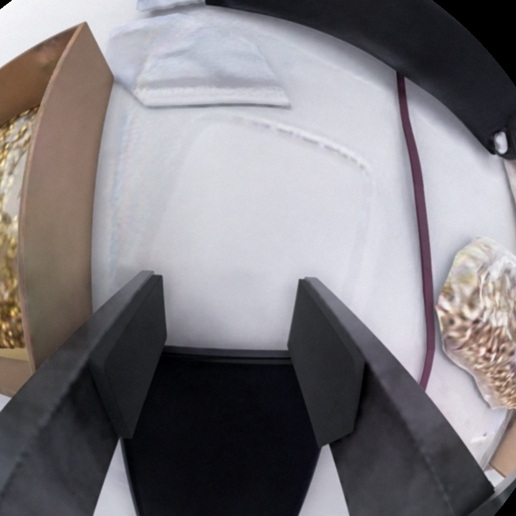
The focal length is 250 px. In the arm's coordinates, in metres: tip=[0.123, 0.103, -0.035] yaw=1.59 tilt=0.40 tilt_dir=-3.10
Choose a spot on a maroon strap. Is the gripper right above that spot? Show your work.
Maroon strap: at (419, 209)
Spot straight below the gripper: (227, 307)
Error right in the picture ≈ 0.084 m
Error up in the picture ≈ 0.045 m
Picture right, in the arm's axes = (cos(yaw), sin(yaw)) = (cos(1.59), sin(1.59)) = (-0.019, 1.000)
Picture up, in the arm's axes = (-sin(yaw), cos(yaw)) = (-1.000, -0.019)
Move = error right × picture right + error up × picture up = 0.084 × (-0.019, 1.000) + 0.045 × (-1.000, -0.019) = (-0.047, 0.083) m
Target = tip + move = (0.123, 0.103) + (-0.047, 0.083) = (0.076, 0.186) m
Length of the move = √((-0.047)² + 0.083²) = 0.095 m
Lined up (within 0.02 m)? 0.095 ≥ 0.02, so no
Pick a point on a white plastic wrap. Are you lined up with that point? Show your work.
White plastic wrap: at (160, 51)
Spot straight below the gripper: (227, 307)
Error right in the picture ≈ -0.040 m
Error up in the picture ≈ 0.128 m
Picture right, in the arm's axes = (cos(yaw), sin(yaw)) = (cos(1.59), sin(1.59)) = (-0.019, 1.000)
Picture up, in the arm's axes = (-sin(yaw), cos(yaw)) = (-1.000, -0.019)
Move = error right × picture right + error up × picture up = -0.040 × (-0.019, 1.000) + 0.128 × (-1.000, -0.019) = (-0.127, -0.042) m
Target = tip + move = (0.123, 0.103) + (-0.127, -0.042) = (-0.004, 0.061) m
Length of the move = √((-0.127)² + (-0.042)²) = 0.134 m
Lined up (within 0.02 m)? 0.134 ≥ 0.02, so no
